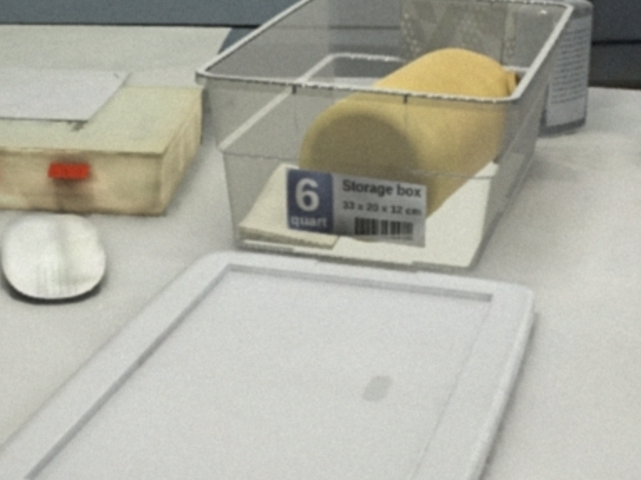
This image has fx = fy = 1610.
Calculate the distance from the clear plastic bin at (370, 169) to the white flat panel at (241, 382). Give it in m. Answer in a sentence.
The actual distance between the clear plastic bin at (370, 169) and the white flat panel at (241, 382) is close to 0.216 m.

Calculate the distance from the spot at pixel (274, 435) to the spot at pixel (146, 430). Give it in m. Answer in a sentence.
The actual distance between the spot at pixel (274, 435) and the spot at pixel (146, 430) is close to 0.060 m.

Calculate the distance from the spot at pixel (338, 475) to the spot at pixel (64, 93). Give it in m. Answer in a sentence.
The actual distance between the spot at pixel (338, 475) and the spot at pixel (64, 93) is close to 0.573 m.

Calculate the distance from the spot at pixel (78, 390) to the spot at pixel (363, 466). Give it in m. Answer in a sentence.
The actual distance between the spot at pixel (78, 390) and the spot at pixel (363, 466) is close to 0.150 m.

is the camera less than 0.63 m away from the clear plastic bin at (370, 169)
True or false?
false

